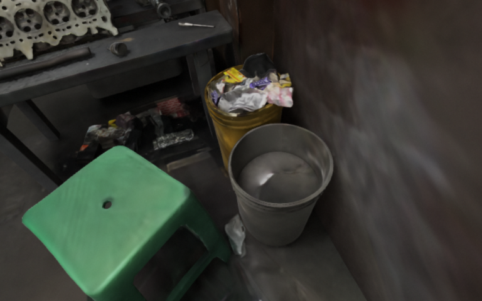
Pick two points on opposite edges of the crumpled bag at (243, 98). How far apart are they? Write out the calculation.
True size ≈ 12.9 cm
Edge pixels: (226, 98), (268, 98)
Size in the image = 268 - 226 = 42 px
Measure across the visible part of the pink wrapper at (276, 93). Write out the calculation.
True size ≈ 9.6 cm
Edge pixels: (262, 90), (292, 98)
Size in the image = sqrt((292 - 262)^2 + (98 - 90)^2) = 31 px
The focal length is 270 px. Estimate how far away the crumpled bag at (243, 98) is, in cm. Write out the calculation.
Distance = focal length * true size / size in the image = 270 * 12.9 / 42 = 82.9 cm
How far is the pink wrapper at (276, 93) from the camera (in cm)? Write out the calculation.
Distance = focal length * true size / size in the image = 270 * 9.6 / 31 = 83.6 cm
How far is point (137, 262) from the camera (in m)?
0.562
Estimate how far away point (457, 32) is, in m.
0.352
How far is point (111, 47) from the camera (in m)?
0.789
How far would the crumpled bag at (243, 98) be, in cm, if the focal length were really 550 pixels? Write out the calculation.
Distance = focal length * true size / size in the image = 550 * 12.9 / 42 = 168.9 cm
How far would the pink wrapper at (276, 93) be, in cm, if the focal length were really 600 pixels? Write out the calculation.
Distance = focal length * true size / size in the image = 600 * 9.6 / 31 = 185.8 cm
